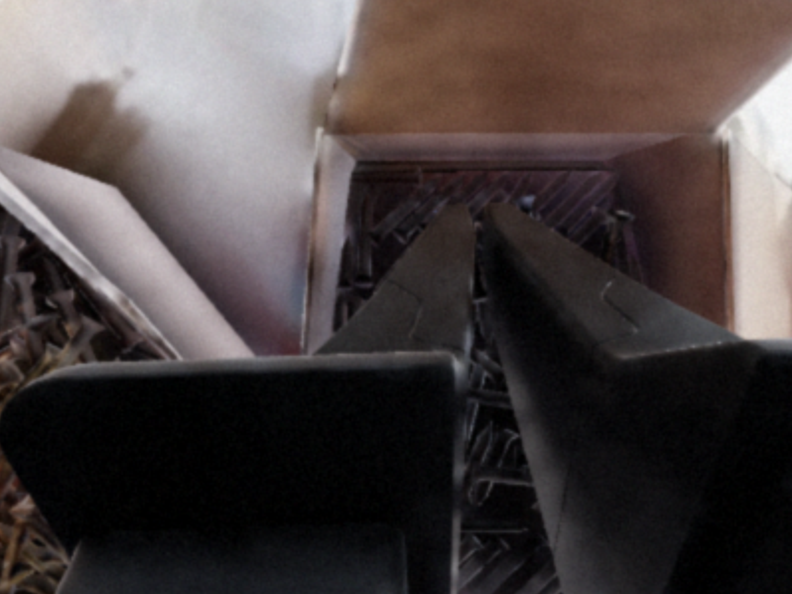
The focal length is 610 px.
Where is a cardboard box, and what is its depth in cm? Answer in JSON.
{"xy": [427, 14], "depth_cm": 9.1}
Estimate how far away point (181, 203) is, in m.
0.170
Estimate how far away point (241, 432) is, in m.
0.038
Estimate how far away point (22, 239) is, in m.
0.125
